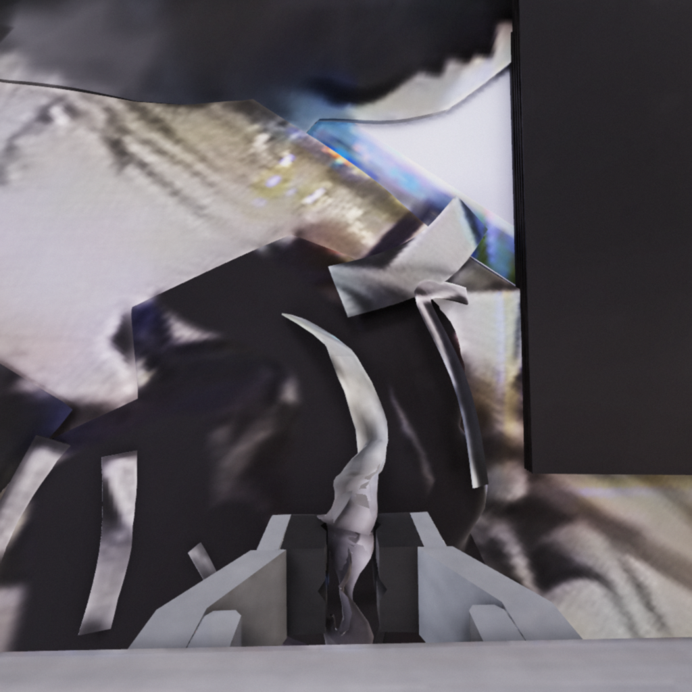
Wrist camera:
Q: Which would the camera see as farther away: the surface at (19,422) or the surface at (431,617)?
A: The surface at (19,422)
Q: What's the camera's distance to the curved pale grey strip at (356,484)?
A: 3.0 inches
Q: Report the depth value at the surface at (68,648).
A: 5.5 inches
